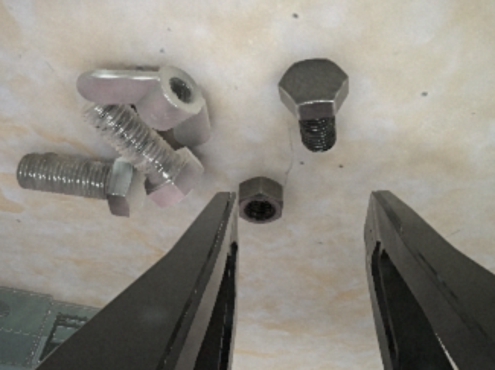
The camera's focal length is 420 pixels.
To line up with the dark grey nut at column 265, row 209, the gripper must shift left.
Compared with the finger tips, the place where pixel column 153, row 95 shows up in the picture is higher.
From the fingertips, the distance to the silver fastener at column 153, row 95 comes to 7 centimetres.
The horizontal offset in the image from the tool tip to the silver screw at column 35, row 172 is 10 centimetres left.
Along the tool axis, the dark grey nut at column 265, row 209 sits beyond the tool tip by 6 centimetres.
